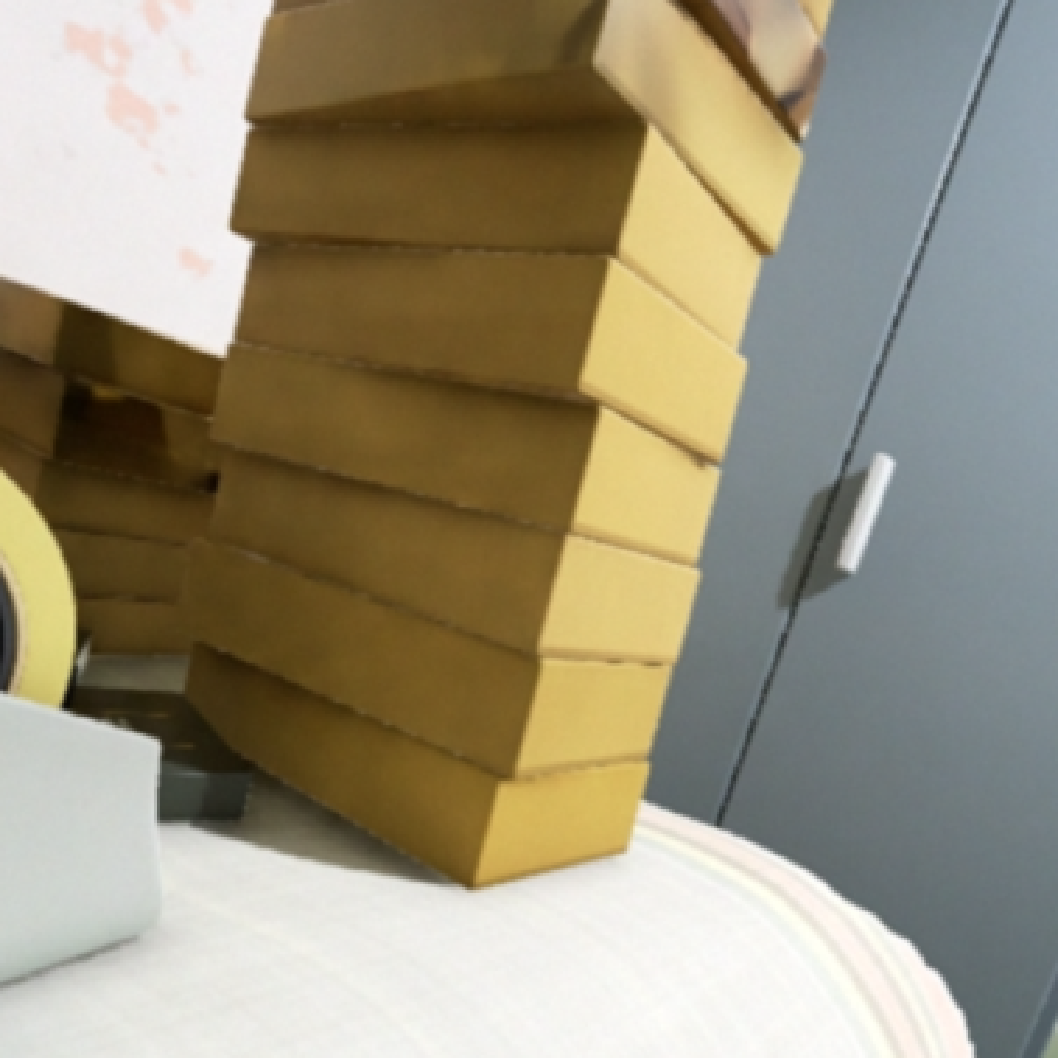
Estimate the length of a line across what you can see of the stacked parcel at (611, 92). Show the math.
Actual span ≈ 21.1 cm
Opposite edges: (292, 11), (789, 138)
Span in pixels = sqrt((789 - 292)^2 + (138 - 11)^2) = 513 px
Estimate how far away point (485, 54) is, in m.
0.29
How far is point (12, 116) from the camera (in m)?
0.72
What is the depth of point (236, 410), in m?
0.39
